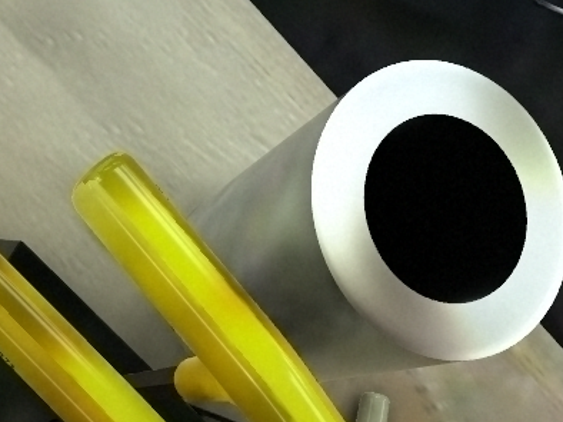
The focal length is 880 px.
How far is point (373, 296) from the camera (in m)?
0.276
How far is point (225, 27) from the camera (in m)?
0.448
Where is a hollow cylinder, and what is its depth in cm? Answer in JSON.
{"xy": [449, 258], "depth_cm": 33.7}
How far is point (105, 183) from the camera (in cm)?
20.3
